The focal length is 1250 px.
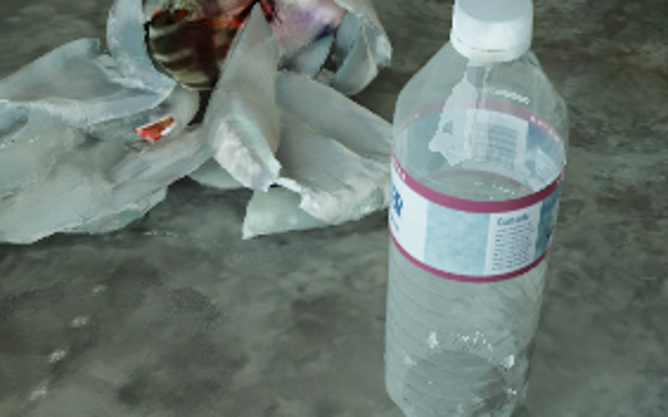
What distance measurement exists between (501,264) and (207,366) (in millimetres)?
163

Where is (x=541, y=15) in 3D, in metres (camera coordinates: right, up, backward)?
(0.135, 0.127, -0.810)

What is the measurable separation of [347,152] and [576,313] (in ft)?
0.47

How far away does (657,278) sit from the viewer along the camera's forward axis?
0.61m

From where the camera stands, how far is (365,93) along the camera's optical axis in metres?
0.73

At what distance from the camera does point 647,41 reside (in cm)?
78.7

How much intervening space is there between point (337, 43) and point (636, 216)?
0.702ft

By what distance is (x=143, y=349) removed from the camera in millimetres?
568

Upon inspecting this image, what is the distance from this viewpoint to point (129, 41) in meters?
0.67

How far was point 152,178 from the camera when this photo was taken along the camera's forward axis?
2.083ft

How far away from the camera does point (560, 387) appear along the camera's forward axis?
54.9 centimetres

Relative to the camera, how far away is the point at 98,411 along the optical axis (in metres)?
0.54

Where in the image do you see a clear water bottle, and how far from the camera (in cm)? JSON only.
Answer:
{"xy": [486, 285], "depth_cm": 46.4}

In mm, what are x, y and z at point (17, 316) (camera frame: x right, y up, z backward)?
(-141, -49, -584)
